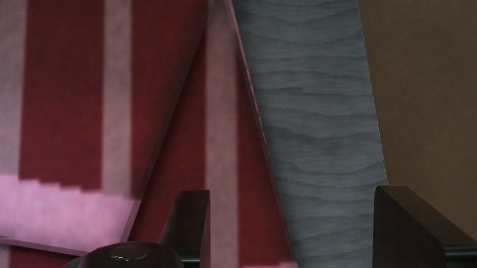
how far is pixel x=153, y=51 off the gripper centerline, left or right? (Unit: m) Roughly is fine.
0.03 m left
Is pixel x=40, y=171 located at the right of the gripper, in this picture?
no
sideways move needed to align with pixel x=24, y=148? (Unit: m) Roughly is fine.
0.06 m left
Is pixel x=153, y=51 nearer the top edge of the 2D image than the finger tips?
yes
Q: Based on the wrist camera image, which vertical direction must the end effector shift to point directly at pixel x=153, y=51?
up
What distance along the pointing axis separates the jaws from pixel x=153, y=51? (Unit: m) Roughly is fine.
~0.03 m
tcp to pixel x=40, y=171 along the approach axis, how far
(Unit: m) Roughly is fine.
~0.02 m
